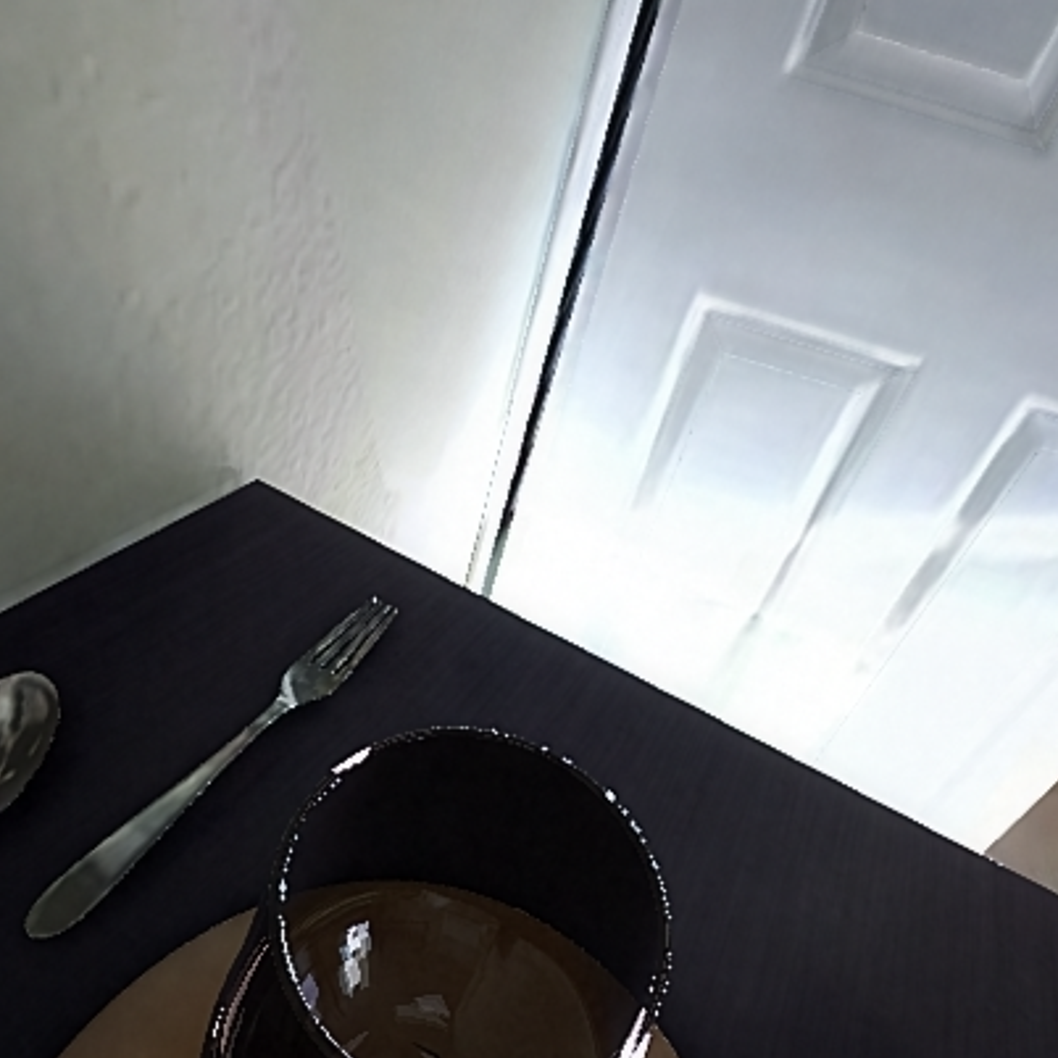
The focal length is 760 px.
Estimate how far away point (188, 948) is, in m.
0.21
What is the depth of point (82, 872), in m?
0.23
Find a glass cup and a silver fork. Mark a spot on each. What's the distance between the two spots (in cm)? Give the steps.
Glass cup: pixel (509, 1030), depth ≈ 20.3 cm
Silver fork: pixel (111, 869), depth ≈ 22.9 cm
Offset across the image ≈ 12.4 cm
Depth offset = 22.9 - 20.3 = 2.6 cm
Distance = sqrt(offset across the image^2 + depth offset^2) = sqrt(12.4^2 + 2.6^2) = 12.7 cm
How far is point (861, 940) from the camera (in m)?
0.28
